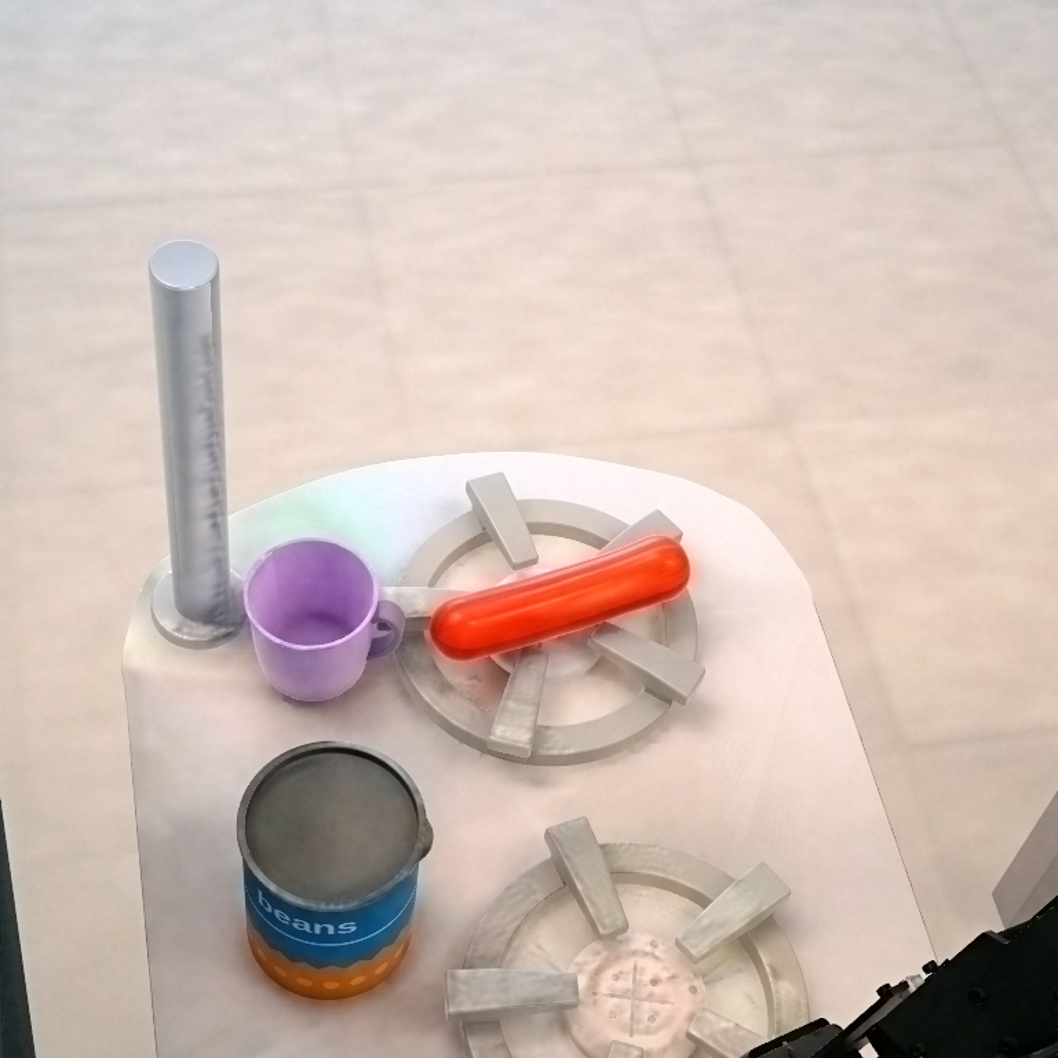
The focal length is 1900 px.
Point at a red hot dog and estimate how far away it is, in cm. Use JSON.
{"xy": [635, 587], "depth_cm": 76.9}
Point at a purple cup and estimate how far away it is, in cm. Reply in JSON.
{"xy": [302, 634], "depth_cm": 78.7}
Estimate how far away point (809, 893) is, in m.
0.741
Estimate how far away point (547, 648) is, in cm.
78.3
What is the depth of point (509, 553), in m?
0.798
